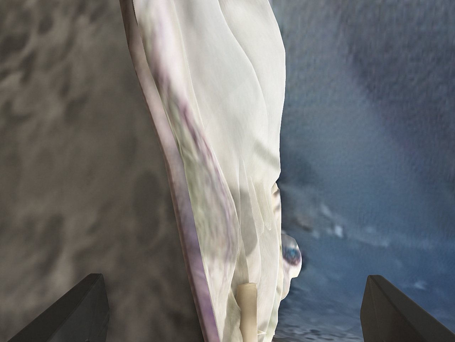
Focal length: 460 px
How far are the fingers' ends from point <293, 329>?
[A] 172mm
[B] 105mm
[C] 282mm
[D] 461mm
[A]

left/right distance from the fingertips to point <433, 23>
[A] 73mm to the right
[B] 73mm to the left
[A]

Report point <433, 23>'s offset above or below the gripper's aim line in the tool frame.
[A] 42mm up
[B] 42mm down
[A]

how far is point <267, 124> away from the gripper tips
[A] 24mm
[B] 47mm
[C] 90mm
[B]

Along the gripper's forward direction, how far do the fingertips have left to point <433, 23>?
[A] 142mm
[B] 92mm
[B]

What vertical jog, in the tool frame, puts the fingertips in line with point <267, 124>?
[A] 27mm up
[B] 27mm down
[A]

